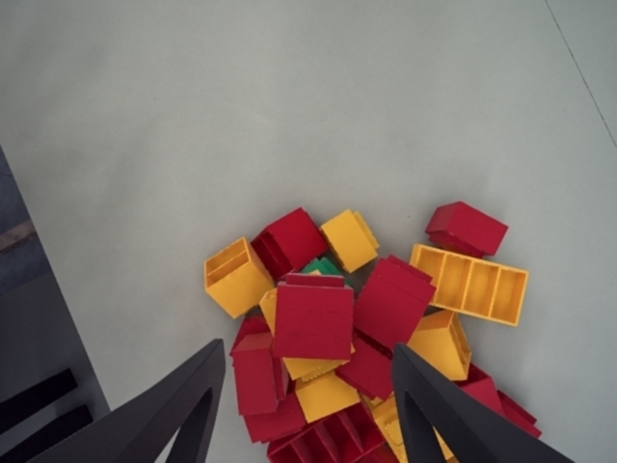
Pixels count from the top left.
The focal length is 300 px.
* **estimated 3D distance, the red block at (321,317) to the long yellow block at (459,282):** 10.1 cm
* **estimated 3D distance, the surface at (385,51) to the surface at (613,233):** 20.0 cm
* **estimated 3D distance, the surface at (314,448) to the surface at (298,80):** 24.4 cm
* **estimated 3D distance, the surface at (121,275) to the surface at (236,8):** 20.1 cm
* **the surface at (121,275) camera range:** 20.5 cm
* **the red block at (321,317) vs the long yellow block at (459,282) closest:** the red block
